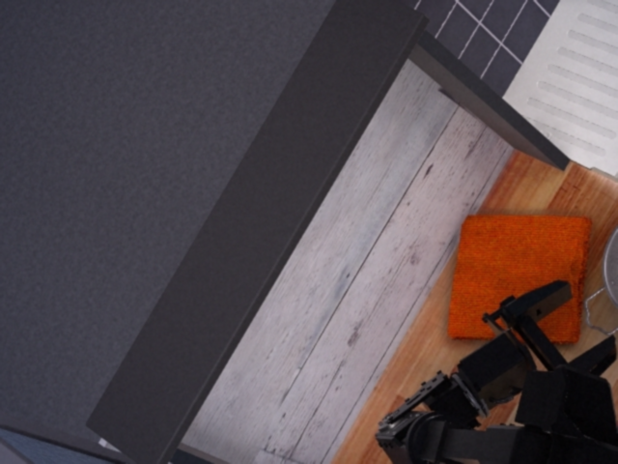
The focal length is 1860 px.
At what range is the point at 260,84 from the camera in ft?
8.552

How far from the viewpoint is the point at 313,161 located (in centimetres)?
127.2

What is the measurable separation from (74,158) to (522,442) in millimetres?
1654

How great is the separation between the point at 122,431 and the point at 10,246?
58.63 inches

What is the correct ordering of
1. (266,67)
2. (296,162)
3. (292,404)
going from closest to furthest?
(296,162), (292,404), (266,67)

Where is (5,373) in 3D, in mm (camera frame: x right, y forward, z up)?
(-437, 2675, -204)

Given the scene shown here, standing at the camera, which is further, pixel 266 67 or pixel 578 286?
pixel 266 67

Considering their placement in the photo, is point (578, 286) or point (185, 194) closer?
point (578, 286)

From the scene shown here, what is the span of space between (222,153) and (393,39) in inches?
53.06

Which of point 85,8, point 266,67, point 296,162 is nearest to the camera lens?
point 296,162

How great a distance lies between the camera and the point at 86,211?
268.8 cm

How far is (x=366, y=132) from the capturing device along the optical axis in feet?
4.517

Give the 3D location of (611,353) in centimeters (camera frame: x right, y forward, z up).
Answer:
(23.0, 141.2, -9.2)

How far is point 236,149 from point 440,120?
3.825 ft

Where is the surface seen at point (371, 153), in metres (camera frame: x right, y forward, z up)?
(0.047, 1.394, 0.059)

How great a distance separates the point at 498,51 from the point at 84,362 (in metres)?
1.223

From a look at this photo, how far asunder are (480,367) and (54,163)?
1.460 meters

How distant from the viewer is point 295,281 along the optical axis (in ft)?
4.572

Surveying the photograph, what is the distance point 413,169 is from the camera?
1.450 m

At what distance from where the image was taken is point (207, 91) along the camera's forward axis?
2.646m

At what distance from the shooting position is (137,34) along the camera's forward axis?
8.970 ft

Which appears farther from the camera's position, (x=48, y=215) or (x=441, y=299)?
(x=48, y=215)

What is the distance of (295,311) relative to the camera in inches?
55.58
